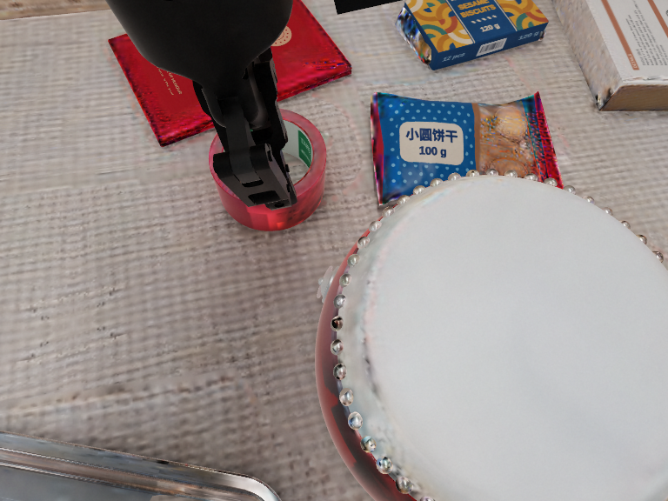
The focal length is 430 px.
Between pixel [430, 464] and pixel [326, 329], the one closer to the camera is pixel [430, 464].
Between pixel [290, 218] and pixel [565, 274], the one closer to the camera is pixel [565, 274].
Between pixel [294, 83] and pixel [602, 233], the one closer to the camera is pixel [602, 233].
